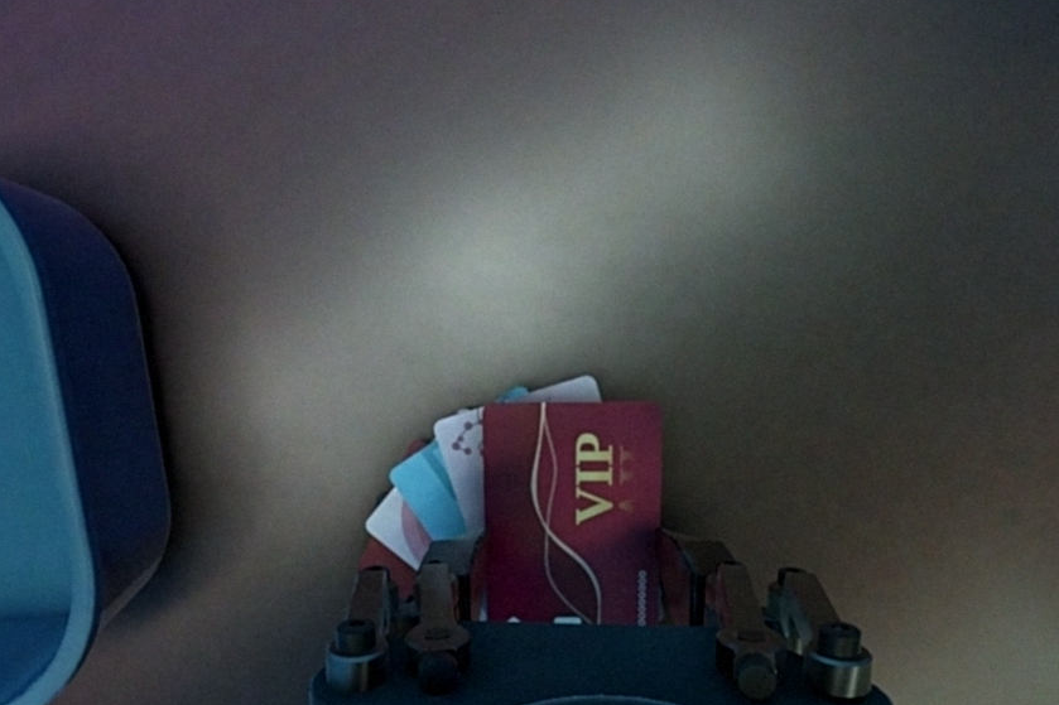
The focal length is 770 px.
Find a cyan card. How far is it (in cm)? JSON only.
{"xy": [432, 477], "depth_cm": 25.3}
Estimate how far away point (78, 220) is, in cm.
23.1
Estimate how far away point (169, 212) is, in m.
0.253
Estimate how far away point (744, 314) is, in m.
0.250
